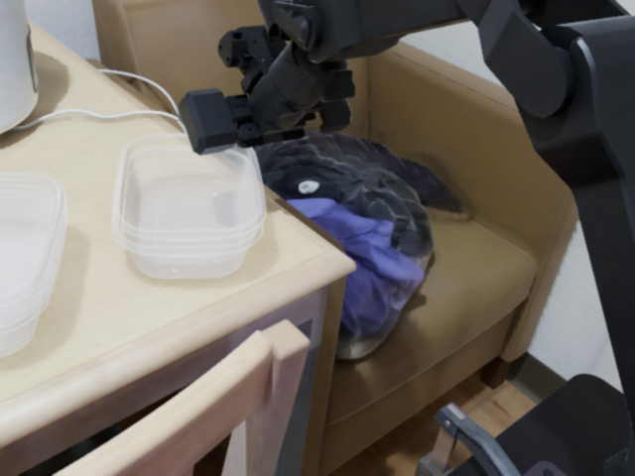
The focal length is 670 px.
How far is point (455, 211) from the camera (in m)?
1.460
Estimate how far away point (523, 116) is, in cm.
37.8
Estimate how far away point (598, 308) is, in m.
1.424
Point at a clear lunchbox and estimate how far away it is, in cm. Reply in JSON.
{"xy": [157, 264], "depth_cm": 66.3}
